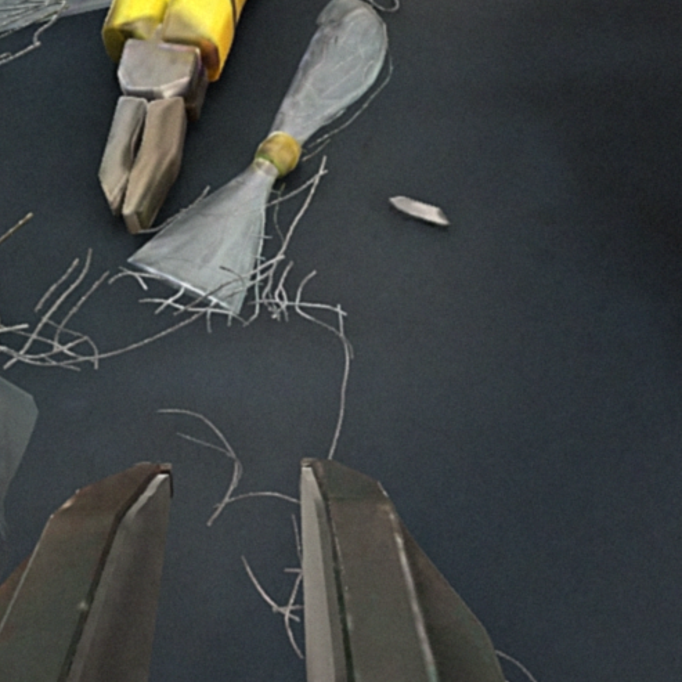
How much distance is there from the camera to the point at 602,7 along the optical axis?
0.248 meters

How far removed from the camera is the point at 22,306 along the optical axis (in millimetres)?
181

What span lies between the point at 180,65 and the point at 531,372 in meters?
0.132

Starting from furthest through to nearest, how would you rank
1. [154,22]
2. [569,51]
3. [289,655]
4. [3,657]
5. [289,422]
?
[569,51] > [154,22] > [289,422] > [289,655] > [3,657]

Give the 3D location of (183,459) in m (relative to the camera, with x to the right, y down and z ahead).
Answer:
(-0.039, 0.029, 0.166)

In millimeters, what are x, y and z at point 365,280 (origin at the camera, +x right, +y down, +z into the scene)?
(6, -17, 193)

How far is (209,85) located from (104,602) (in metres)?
0.191

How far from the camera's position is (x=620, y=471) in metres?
0.174

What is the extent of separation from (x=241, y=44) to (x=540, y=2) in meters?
0.103

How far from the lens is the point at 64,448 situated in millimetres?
164

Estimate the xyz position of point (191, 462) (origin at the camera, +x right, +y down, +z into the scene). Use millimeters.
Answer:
(-37, 30, 166)

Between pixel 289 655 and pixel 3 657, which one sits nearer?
pixel 3 657

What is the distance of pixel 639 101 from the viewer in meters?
0.229

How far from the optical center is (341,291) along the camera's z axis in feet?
0.625

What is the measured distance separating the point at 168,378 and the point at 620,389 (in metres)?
0.116

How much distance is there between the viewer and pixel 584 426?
0.586ft

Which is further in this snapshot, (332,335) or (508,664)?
(332,335)

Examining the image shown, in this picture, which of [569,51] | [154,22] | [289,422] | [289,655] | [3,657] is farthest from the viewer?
[569,51]

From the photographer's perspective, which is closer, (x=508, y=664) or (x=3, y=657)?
(x=3, y=657)

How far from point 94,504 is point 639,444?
144mm

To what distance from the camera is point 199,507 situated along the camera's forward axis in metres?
0.161

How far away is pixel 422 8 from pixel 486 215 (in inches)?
3.35

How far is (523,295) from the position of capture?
194 mm
